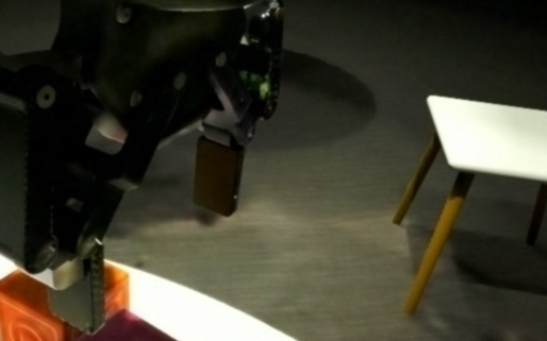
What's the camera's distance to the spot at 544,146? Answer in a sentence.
The spot at 544,146 has a depth from the camera of 1.41 m.
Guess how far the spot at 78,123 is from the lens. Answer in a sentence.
The camera depth at the spot at 78,123 is 0.19 m.
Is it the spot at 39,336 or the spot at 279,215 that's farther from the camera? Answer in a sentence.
Comparing how far the spot at 39,336 and the spot at 279,215 are from the camera, the farther is the spot at 279,215.
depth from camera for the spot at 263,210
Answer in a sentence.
Relative to the camera, the spot at 263,210 sits at a depth of 1.84 m.
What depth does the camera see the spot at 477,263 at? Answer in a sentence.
From the lens, the spot at 477,263 is about 1.72 m away.
